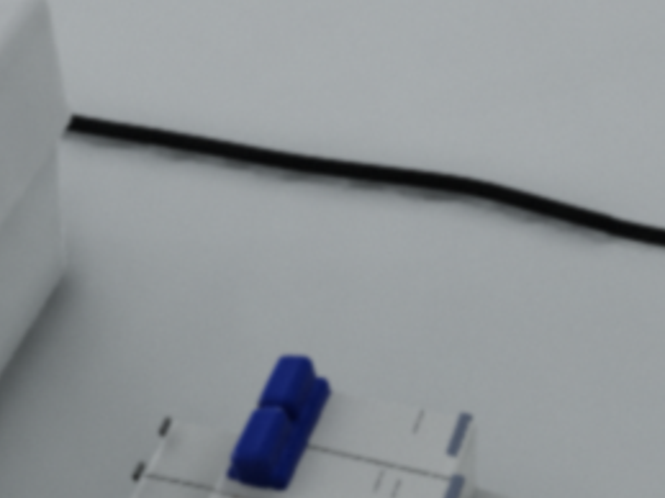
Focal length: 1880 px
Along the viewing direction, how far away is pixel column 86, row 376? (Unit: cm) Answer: 50.1 centimeters
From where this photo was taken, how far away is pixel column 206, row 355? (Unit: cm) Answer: 50.8 centimeters
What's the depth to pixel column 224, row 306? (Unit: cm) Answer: 52.4 centimeters
